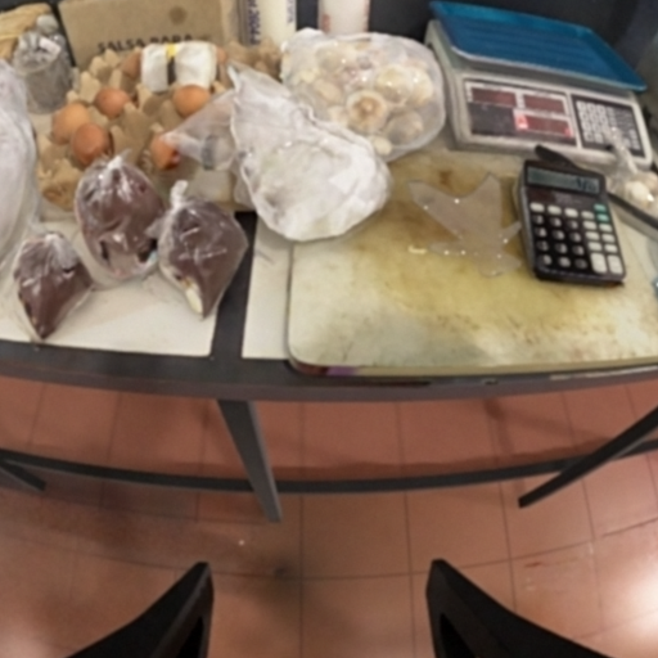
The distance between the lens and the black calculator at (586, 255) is 42cm.
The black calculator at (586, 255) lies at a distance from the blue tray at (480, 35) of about 41cm.
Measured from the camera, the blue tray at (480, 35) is 58cm away.
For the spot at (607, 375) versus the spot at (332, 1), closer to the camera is the spot at (607, 375).
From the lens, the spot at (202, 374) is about 38cm away.
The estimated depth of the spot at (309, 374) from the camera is 39cm.
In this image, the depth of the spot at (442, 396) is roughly 41cm.
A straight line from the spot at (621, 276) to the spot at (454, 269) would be 18cm long.
